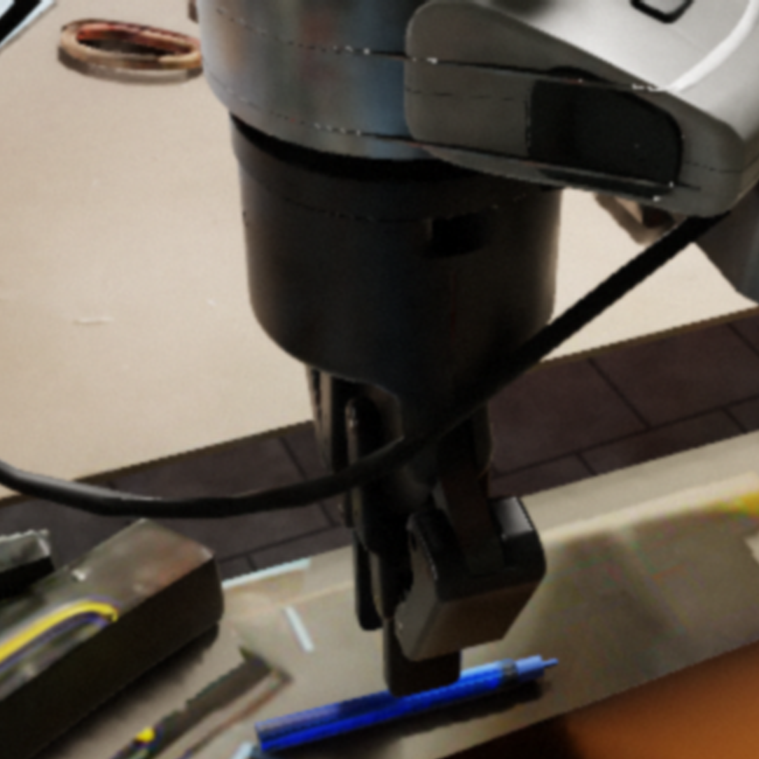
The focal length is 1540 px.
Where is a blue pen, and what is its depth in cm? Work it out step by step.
Location: (491, 673)
Opposite edges: (257, 739), (557, 662)
Apparent size = sqrt((557 - 257)**2 + (739 - 662)**2) = 310 px
Real size ~ 9.7 cm
Depth = focal length * real size / apparent size = 1540 * 9.7 / 310 = 48.2 cm
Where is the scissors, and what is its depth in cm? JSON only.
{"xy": [117, 29], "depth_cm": 74.3}
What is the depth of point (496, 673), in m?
0.477
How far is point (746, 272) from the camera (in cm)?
34.0
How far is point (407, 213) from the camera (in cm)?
32.0
